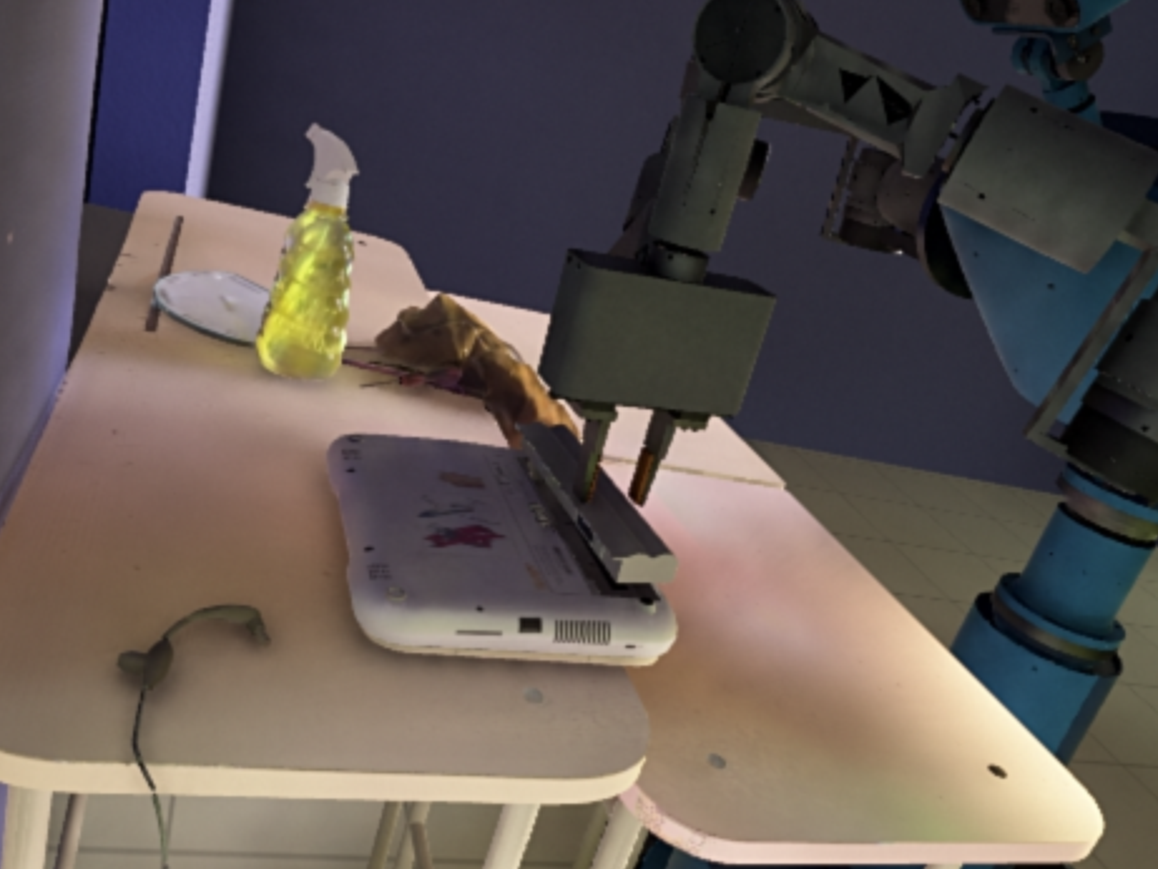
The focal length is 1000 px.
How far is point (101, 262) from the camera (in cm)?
159.6
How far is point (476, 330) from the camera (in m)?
1.071
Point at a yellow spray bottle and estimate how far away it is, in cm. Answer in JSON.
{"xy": [290, 325], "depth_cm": 90.2}
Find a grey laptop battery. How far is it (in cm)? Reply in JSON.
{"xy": [644, 551], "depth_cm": 62.9}
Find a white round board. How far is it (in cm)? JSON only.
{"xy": [217, 315], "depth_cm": 101.3}
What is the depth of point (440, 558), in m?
0.634
